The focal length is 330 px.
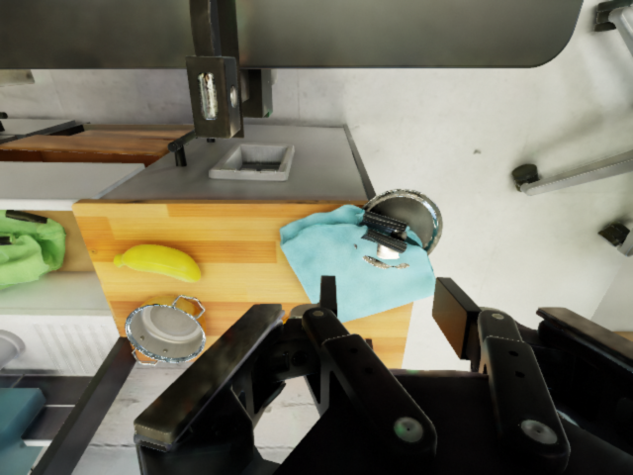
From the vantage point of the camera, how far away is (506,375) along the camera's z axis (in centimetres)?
8.2

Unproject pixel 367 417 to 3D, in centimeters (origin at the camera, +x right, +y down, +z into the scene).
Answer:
(1.1, 3.9, 7.3)

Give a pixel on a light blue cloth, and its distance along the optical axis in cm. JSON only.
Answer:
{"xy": [329, 244], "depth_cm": 37.6}

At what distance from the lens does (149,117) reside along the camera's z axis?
0.864 metres

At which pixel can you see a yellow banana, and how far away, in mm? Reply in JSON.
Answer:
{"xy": [179, 263], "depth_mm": 370}

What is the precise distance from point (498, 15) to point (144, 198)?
37.9cm

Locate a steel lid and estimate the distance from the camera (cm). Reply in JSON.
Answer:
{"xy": [421, 224], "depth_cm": 36.2}

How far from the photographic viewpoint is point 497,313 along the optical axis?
121mm

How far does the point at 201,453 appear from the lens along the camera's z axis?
2.63 inches

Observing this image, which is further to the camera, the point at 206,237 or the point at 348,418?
the point at 206,237

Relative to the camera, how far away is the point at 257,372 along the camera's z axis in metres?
0.113

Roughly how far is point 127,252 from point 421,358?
120.4 cm

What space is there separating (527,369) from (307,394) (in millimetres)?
399

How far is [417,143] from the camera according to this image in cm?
89.6

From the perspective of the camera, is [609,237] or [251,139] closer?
[251,139]

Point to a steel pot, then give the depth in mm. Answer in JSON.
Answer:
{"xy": [175, 332], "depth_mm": 453}

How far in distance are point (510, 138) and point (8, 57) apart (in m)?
1.001

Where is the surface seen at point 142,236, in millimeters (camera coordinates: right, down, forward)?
(-200, -2, 382)

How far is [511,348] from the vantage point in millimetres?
93

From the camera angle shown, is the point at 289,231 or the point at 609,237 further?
the point at 609,237

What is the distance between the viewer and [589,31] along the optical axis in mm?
771
